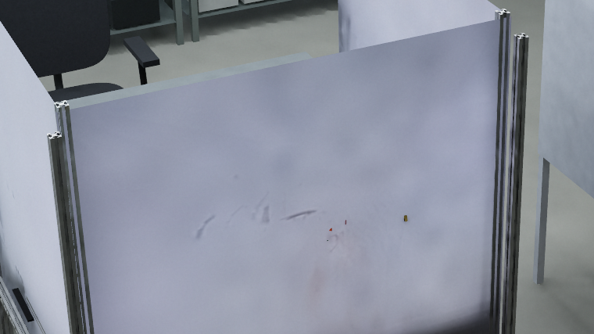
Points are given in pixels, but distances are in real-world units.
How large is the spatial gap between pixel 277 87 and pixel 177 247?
49.5 centimetres

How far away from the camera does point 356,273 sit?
14.413 ft

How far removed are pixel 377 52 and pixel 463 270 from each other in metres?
0.785

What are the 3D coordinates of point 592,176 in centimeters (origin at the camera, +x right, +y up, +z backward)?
(103.0, -3.3, -554.7)

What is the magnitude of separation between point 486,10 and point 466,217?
585 millimetres

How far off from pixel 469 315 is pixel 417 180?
1.714 ft

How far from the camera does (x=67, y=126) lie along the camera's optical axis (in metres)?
3.829

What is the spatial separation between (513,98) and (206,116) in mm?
882

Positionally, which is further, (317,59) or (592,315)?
(592,315)

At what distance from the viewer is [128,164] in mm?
3947

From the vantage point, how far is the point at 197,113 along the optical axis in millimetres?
3963

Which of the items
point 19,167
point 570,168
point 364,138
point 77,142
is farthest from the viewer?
point 570,168

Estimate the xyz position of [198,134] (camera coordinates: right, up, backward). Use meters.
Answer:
(-0.246, 0.080, -3.992)

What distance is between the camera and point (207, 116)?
3.979 metres

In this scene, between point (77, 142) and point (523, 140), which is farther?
point (523, 140)

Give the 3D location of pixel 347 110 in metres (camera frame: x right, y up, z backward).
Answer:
(0.131, 0.147, -4.143)

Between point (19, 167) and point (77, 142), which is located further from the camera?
point (19, 167)

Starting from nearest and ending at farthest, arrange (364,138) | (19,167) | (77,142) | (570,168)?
(77,142) → (364,138) → (19,167) → (570,168)

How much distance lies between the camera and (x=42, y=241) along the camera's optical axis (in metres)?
4.382

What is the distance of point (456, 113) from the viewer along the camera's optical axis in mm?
4290

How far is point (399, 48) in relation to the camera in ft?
13.534

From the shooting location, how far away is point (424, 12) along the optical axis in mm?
4703

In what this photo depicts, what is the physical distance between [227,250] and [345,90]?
0.525m
